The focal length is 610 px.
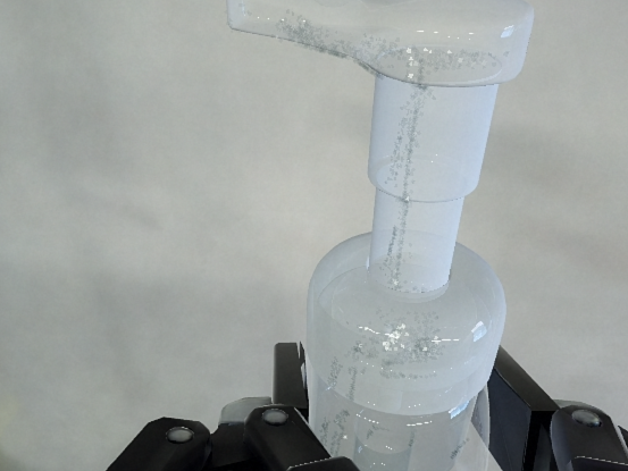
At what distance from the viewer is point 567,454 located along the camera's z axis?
0.11m

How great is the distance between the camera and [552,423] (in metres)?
0.12

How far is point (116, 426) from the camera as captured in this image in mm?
291

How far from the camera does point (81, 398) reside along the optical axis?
0.28m

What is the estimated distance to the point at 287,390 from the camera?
13.2 cm

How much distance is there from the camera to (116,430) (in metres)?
0.29

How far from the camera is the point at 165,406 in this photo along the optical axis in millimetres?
281
